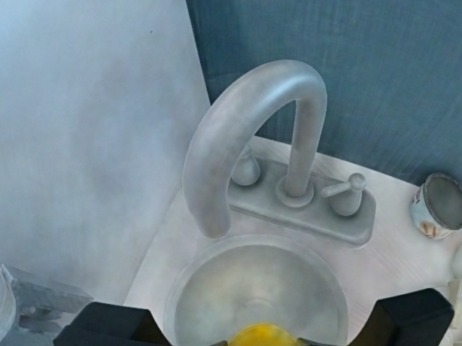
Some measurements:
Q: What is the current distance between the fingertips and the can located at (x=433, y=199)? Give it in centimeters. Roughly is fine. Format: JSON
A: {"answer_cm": 20}
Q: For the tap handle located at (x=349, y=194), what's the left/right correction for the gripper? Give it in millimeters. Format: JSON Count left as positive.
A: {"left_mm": -73}
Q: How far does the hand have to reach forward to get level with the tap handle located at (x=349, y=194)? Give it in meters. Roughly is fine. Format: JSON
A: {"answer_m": 0.07}
